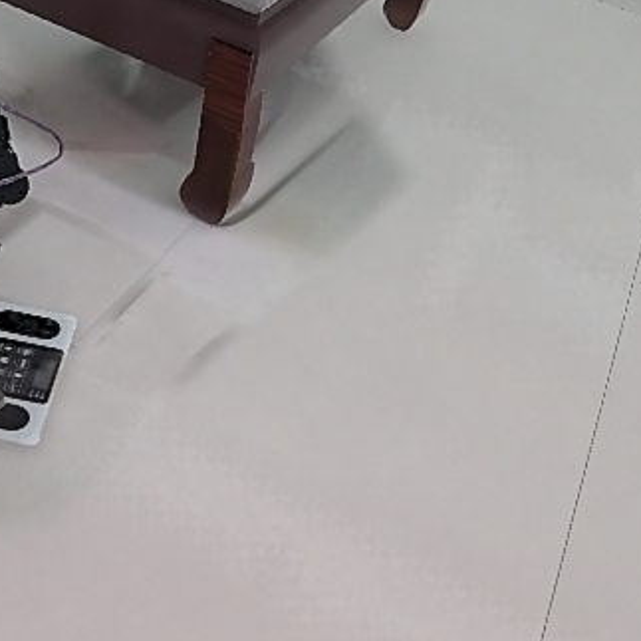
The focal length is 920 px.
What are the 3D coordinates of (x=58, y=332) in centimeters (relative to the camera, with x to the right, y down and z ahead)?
(-38.4, 1.7, 131.8)

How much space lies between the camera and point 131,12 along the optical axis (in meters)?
1.449

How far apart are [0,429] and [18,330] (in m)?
0.190

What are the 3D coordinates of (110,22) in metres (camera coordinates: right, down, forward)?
(-0.340, -0.482, 1.473)

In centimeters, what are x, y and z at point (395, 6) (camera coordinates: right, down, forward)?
(19.2, -81.0, 243.1)

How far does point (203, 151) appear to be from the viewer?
1.532 meters

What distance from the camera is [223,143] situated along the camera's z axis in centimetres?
150.9

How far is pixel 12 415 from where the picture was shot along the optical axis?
1.183 meters

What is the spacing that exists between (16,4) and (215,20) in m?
0.371

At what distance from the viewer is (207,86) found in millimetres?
1461

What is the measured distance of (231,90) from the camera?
145.0 cm

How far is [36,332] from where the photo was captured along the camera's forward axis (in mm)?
1306

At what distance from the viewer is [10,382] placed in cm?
122.4

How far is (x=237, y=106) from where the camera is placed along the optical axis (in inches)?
57.53
